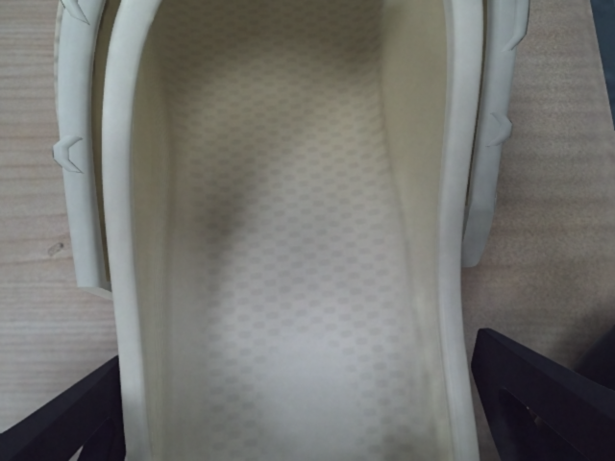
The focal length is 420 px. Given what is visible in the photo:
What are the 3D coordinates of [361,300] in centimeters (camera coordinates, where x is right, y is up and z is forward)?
(1.5, -1.9, 11.6)

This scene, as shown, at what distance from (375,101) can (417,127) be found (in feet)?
0.123

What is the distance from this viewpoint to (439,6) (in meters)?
0.076

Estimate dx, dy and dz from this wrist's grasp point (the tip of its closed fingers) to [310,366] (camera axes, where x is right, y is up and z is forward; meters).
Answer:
(0.001, -0.002, 0.002)

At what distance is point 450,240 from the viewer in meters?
0.087

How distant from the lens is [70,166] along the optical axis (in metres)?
0.078

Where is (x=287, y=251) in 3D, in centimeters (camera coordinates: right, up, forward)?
(-0.6, -0.6, 12.0)

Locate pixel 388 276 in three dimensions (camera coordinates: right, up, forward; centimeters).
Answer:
(2.2, -1.3, 11.6)

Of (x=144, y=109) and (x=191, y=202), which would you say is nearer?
(x=144, y=109)

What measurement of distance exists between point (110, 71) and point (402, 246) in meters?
0.080

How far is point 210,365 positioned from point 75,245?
47 millimetres

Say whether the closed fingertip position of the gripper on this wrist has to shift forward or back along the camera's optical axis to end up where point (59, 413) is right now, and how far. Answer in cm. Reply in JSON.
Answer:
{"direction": "back", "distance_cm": 3.3}

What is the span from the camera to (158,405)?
9.6 centimetres

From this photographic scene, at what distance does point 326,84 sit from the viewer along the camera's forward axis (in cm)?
13.7

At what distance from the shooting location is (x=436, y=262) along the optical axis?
0.294 feet

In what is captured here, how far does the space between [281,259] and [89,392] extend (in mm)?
56

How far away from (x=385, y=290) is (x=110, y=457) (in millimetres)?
77

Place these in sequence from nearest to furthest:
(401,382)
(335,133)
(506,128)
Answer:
(506,128) < (401,382) < (335,133)

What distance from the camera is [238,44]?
141 millimetres

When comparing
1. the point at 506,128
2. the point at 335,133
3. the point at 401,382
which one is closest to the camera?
the point at 506,128

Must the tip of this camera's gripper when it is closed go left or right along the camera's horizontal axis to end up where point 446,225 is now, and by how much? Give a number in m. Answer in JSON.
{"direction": "right", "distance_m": 0.029}

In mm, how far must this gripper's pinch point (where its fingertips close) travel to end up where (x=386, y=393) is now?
23

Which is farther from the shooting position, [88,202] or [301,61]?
[301,61]

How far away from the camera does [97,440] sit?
9.5 centimetres

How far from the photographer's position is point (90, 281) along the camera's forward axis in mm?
85

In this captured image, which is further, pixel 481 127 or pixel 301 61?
pixel 301 61
